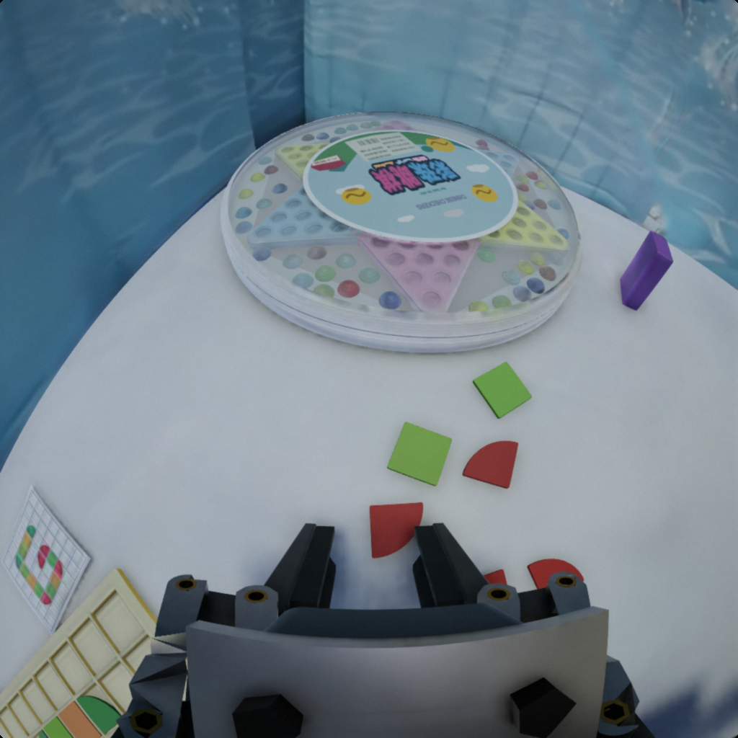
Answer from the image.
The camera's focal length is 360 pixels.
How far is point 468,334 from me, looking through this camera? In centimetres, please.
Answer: 18.9 centimeters
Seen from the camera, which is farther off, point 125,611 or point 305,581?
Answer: point 125,611
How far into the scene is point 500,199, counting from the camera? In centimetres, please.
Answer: 23.7 centimeters
